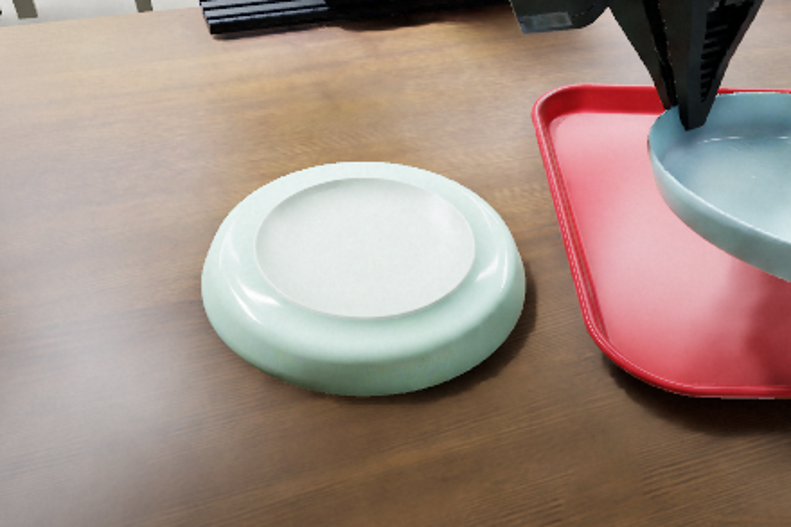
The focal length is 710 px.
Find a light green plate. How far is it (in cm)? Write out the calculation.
Location: (383, 324)
Endpoints: (201, 278), (524, 278)
Size in pixels = 524 - 201 = 323 px
Physical size ≈ 17.3 cm
Distance = focal length · physical size / size in pixels = 710 · 17.3 / 323 = 38.0 cm
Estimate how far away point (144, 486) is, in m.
0.309
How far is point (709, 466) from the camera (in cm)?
32.6
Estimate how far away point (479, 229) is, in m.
0.405
